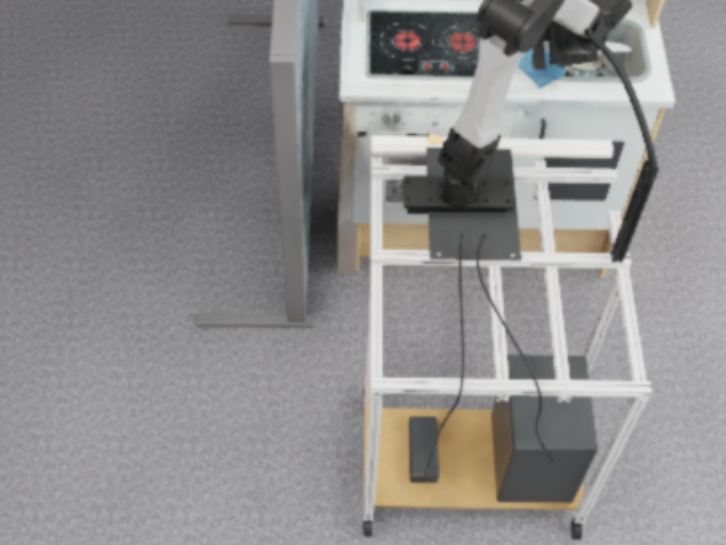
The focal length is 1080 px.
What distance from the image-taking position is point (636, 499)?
7.704 feet

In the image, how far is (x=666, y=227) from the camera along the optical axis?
276.3 cm

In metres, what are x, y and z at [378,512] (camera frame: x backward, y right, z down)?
(-2.320, 0.033, 0.513)

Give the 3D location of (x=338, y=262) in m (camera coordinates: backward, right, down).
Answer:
(-2.623, -0.058, -0.024)

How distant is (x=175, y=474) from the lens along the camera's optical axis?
2.36m

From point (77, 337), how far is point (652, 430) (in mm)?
1344

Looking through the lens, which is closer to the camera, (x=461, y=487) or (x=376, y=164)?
(x=376, y=164)

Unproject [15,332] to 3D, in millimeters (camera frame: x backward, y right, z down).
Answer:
(-2551, -820, 141)

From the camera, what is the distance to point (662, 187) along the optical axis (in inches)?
111.58

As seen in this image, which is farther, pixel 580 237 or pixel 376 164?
pixel 580 237

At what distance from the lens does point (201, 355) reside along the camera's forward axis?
99.47 inches

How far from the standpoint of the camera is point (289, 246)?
2304 millimetres

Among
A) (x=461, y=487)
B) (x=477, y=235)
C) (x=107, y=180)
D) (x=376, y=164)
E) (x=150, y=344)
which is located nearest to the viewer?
(x=477, y=235)

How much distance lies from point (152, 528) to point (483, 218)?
980mm

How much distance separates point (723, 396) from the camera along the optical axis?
249.4cm

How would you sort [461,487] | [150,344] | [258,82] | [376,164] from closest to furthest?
[376,164], [461,487], [150,344], [258,82]

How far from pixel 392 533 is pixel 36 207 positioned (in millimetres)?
1236

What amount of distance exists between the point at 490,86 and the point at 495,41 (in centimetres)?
7.5

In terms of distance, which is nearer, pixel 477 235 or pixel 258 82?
pixel 477 235

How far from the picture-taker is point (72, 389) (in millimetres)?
2470

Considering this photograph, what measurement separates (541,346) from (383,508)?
0.56 meters

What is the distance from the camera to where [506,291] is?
104.07 inches

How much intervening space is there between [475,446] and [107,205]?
1.14 m
